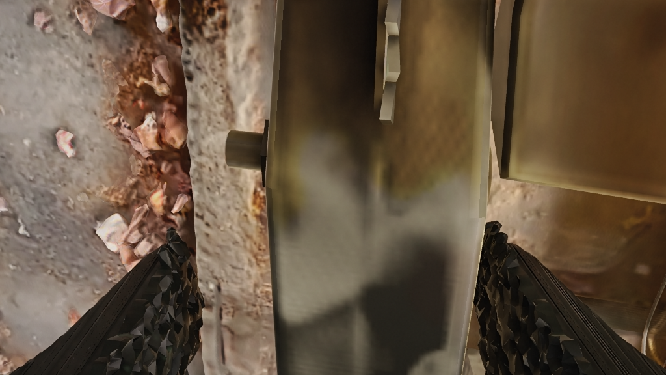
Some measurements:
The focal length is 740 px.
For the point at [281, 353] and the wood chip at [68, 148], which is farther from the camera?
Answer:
the wood chip at [68, 148]
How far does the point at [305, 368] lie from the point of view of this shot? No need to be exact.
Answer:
~9 cm
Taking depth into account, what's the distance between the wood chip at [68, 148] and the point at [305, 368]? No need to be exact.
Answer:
~122 cm
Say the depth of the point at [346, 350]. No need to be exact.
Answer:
~9 cm
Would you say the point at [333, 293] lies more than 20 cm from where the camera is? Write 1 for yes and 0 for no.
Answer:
0
